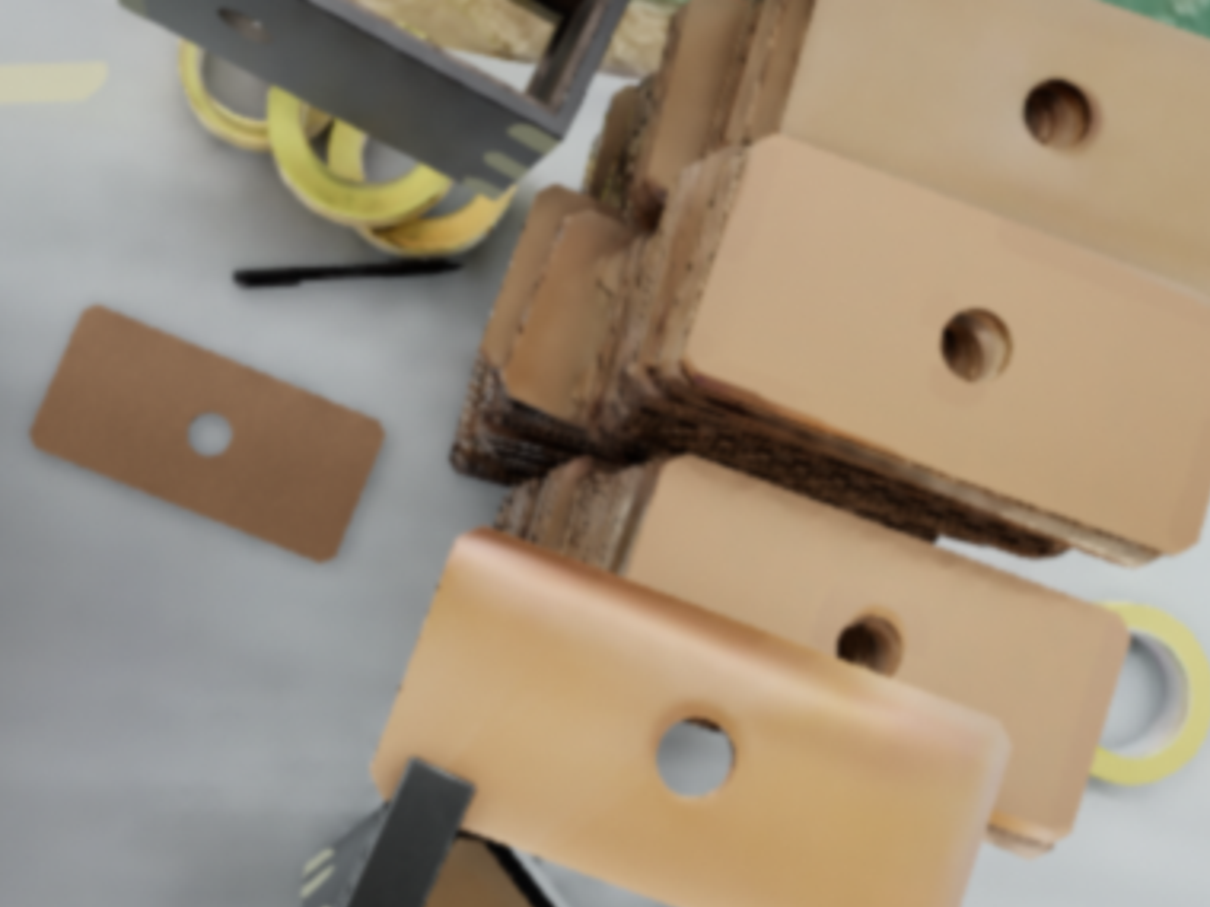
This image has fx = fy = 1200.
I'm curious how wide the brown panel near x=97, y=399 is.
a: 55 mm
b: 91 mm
b
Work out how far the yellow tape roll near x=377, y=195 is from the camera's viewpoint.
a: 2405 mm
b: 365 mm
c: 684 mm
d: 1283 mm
c
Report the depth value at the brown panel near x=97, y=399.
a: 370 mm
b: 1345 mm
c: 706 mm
c
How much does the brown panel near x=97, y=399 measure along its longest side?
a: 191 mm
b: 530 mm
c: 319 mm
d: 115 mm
a
